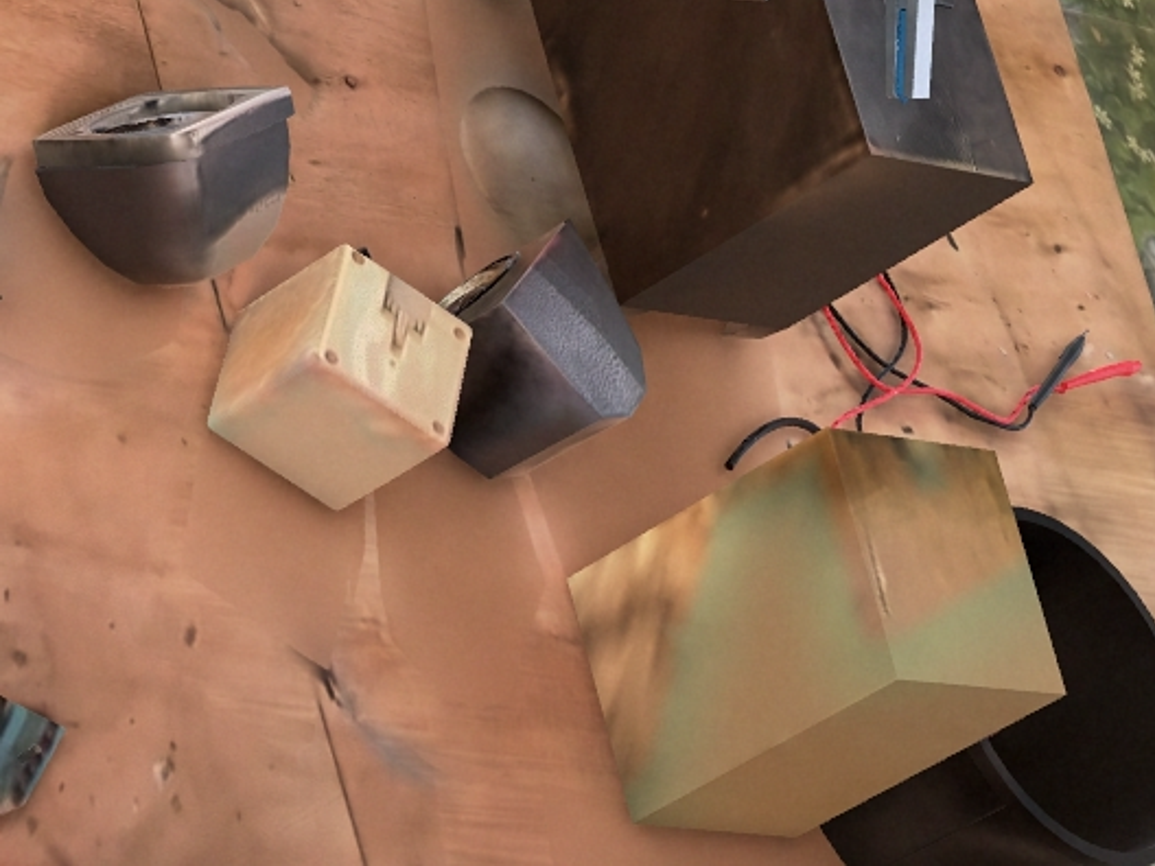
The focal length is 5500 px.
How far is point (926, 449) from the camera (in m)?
3.076
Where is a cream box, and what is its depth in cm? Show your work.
Pixel: (346, 385)
Edges: (279, 474), (405, 284)
Size in the image = sqrt((405 - 279)^2 + (474 - 284)^2) = 228 px
Physical size ≈ 12.4 cm
Depth = focal length * physical size / size in the image = 5500 * 12.4 / 228 = 299.1 cm
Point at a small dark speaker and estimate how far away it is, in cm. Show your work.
Pixel: (187, 156)
Edges: (42, 186), (288, 186)
Size in the image = 288 - 42 = 246 px
Physical size ≈ 13.2 cm
Depth = focal length * physical size / size in the image = 5500 * 13.2 / 246 = 295.1 cm
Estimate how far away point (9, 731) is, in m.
2.736
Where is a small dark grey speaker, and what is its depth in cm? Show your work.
Pixel: (526, 307)
Edges: (477, 273), (572, 448)
Size in the image = sqrt((572 - 477)^2 + (448 - 273)^2) = 199 px
Physical size ≈ 11.4 cm
Depth = focal length * physical size / size in the image = 5500 * 11.4 / 199 = 315.1 cm
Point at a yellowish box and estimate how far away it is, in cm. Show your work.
Pixel: (768, 624)
Edges: (610, 738), (1016, 523)
Size in the image = sqrt((1016 - 610)^2 + (738 - 523)^2) = 459 px
Physical size ≈ 25.8 cm
Depth = focal length * physical size / size in the image = 5500 * 25.8 / 459 = 309.2 cm
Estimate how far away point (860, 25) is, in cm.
316.8
